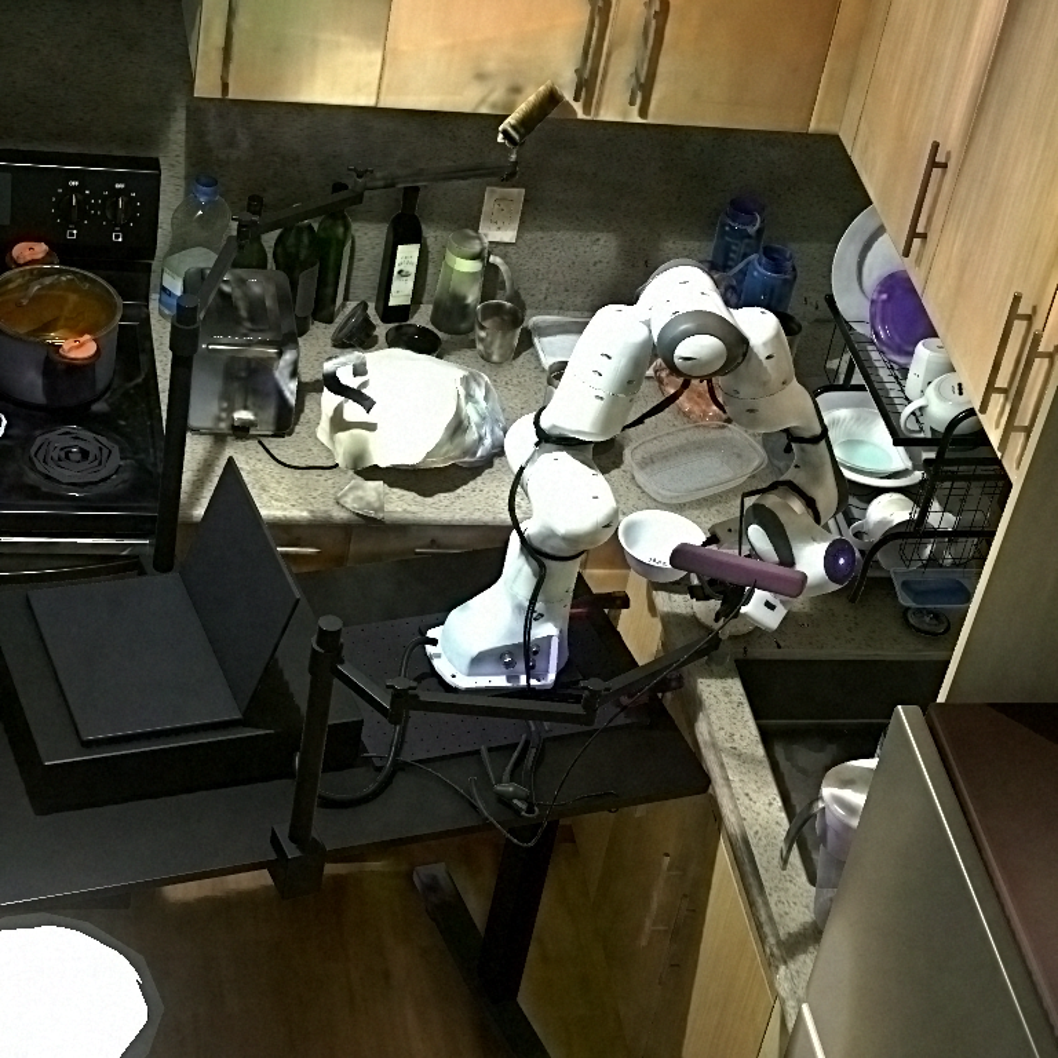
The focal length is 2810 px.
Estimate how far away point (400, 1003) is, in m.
4.961
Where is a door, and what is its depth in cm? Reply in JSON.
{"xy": [708, 1018], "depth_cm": 435.4}
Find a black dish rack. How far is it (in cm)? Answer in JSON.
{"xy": [878, 400], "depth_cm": 452.2}
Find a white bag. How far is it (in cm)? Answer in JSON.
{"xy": [364, 430], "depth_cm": 465.6}
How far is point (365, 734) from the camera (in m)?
4.200
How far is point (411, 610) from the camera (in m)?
4.462
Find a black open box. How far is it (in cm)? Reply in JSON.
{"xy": [166, 682], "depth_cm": 407.7}
